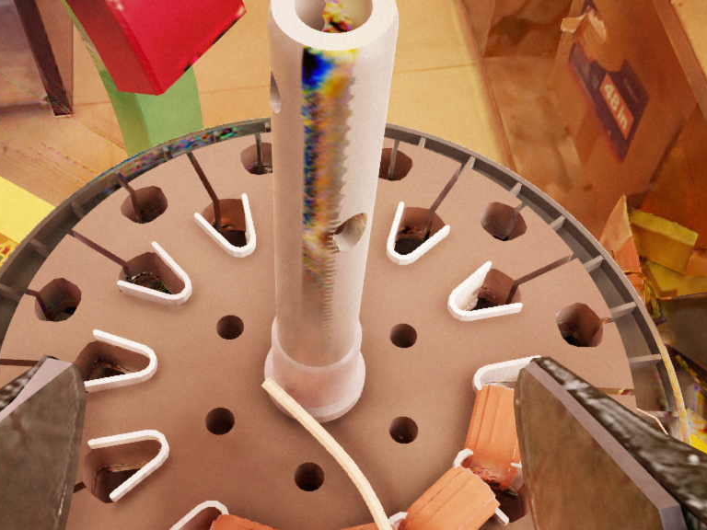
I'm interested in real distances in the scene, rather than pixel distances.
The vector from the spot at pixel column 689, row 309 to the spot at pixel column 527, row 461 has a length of 69cm.
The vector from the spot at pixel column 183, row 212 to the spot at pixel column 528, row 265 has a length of 8cm.
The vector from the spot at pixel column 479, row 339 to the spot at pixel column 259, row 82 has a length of 96cm.
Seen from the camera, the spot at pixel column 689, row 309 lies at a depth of 78cm.
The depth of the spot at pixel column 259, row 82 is 111cm.
